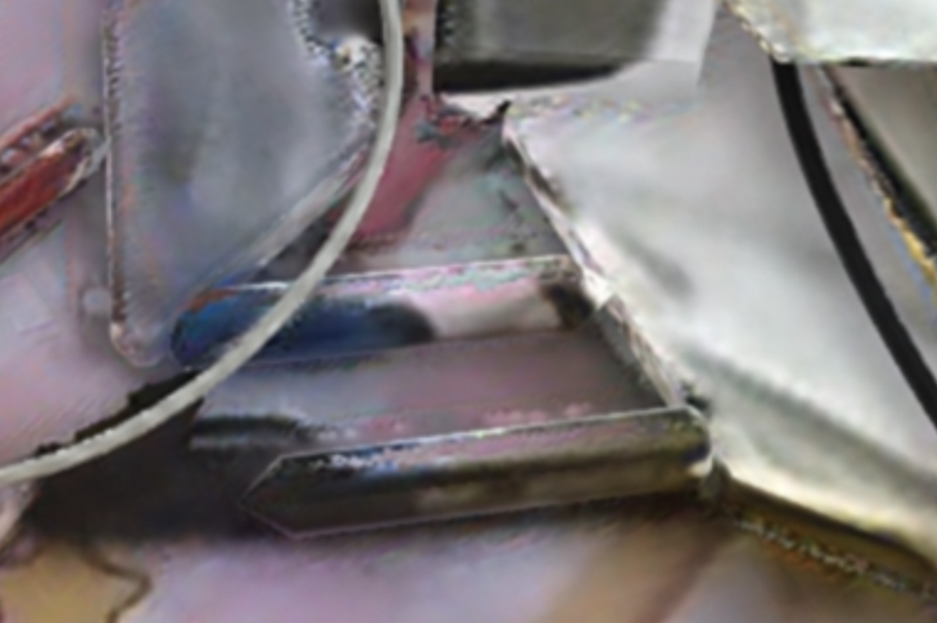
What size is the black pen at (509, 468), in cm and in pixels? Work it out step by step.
Actual size ≈ 6.9 cm
Opposite edges: (240, 502), (711, 443)
Apparent size = √((711 − 240)² + (502 − 443)²) = 475 px
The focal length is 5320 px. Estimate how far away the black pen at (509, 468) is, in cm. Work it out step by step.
Distance = focal length × actual size / apparent size = 5320 × 6.9 / 475 = 77.3 cm
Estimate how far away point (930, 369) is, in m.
0.791
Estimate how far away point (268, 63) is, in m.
0.820
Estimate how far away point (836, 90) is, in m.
0.834
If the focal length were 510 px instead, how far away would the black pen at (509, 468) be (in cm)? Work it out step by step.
Distance = focal length × actual size / apparent size = 510 × 6.9 / 475 = 7.4 cm
